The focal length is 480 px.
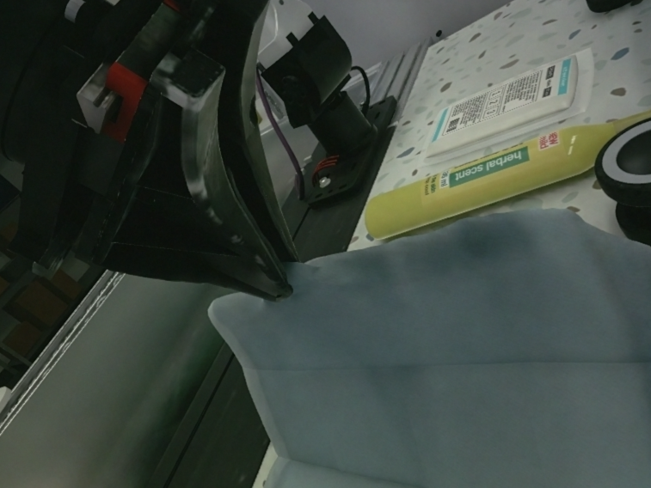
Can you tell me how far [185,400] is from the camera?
425 millimetres

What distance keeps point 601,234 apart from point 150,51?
139mm

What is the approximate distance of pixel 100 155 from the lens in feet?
0.402

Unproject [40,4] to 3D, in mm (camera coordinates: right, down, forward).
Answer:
(-73, -62, 119)

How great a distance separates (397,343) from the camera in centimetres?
21.8

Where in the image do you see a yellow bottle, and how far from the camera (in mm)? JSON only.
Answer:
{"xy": [385, 210], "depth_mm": 402}

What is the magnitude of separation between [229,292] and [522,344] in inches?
15.23

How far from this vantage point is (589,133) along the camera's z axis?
12.71 inches

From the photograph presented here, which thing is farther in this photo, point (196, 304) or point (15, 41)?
point (196, 304)

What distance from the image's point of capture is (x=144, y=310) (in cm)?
65.1

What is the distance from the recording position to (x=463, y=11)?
2.379 ft

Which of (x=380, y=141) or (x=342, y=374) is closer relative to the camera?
(x=342, y=374)

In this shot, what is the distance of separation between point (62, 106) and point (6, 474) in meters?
0.621

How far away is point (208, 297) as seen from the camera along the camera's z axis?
55.4 cm

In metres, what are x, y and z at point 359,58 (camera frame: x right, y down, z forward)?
(0.057, -0.319, 0.828)

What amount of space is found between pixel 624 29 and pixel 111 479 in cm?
59.9

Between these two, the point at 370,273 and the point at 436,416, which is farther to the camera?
the point at 436,416

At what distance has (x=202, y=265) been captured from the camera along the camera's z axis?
7.75 inches
